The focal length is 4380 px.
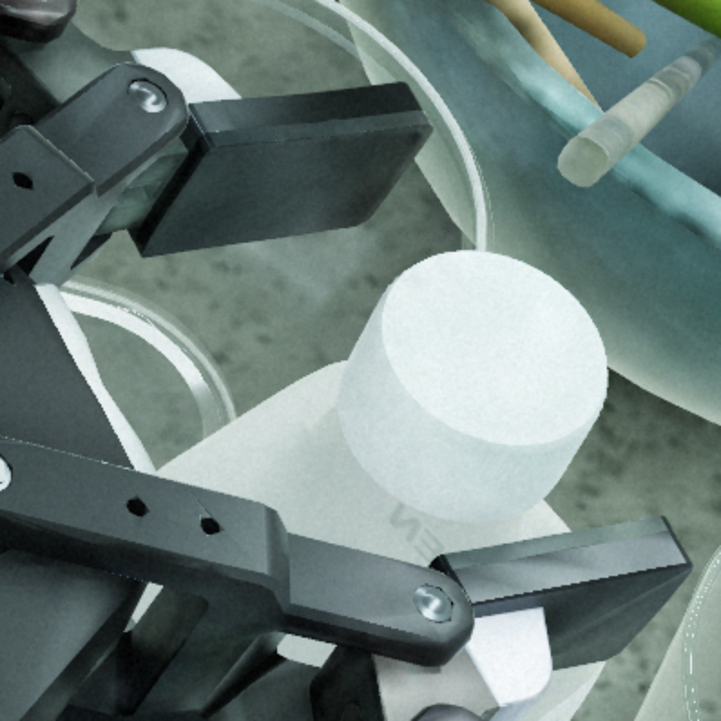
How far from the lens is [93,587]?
485 millimetres

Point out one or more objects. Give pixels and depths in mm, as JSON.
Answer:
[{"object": "translucent rod", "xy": [678, 78], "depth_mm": 756}]

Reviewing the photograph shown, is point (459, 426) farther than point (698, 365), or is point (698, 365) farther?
point (698, 365)

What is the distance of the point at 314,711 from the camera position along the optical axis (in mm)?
512

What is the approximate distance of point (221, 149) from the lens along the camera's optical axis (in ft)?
1.767

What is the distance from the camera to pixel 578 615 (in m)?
0.526

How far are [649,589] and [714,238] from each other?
0.607ft

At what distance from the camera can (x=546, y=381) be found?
536 millimetres

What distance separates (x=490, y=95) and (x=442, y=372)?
20.3 centimetres

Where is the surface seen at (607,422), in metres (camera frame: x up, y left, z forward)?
(-0.012, -0.046, 0.820)

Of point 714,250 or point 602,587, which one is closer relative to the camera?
point 602,587

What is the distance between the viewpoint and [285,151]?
1.793ft

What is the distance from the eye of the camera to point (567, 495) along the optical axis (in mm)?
807

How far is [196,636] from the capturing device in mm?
494

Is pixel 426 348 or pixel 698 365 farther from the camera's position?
pixel 698 365

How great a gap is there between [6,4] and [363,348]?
0.060 meters

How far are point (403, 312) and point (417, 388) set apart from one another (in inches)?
0.44

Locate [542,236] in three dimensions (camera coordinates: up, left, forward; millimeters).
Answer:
(21, -31, 748)
